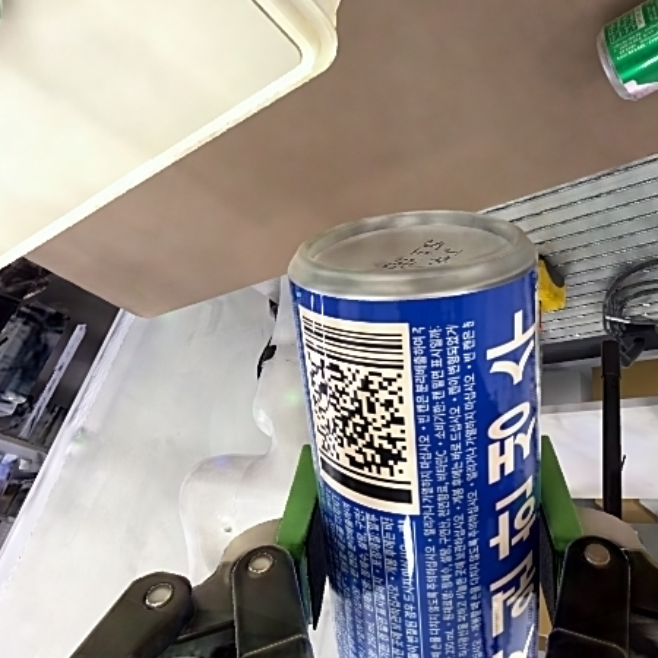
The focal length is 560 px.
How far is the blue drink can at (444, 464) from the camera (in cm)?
11.6
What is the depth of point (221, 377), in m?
1.874
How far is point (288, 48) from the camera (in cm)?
17.3
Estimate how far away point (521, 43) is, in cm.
39.4
